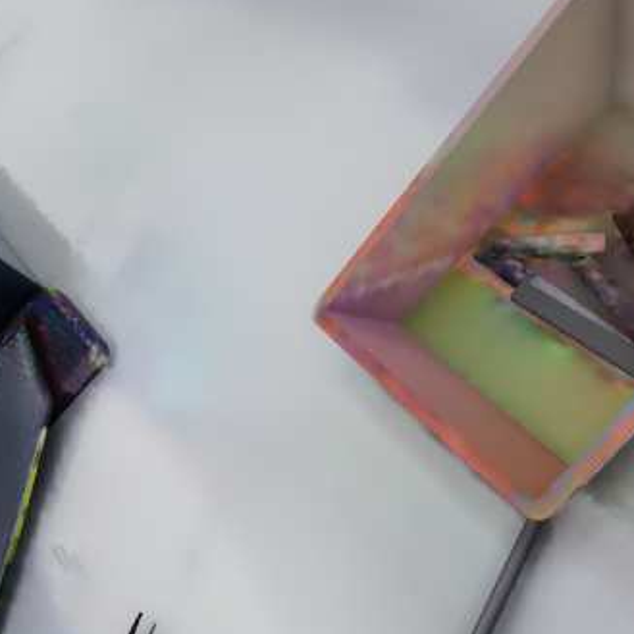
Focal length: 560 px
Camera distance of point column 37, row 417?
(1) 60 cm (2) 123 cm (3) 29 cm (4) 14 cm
(3)

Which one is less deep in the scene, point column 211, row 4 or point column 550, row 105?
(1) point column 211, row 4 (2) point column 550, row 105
(2)

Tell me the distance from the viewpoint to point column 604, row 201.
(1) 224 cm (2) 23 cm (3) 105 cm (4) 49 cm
(2)

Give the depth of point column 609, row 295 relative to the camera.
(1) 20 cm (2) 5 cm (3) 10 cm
(1)

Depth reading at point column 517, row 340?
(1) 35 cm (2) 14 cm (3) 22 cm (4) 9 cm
(3)

